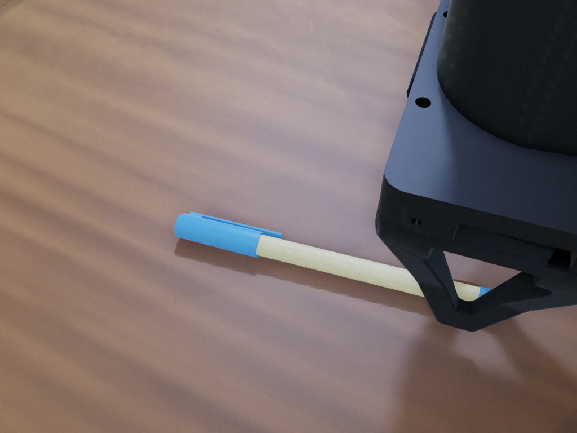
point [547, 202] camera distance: 14.1 centimetres
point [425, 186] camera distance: 14.4 centimetres
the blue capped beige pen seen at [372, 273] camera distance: 25.3 centimetres
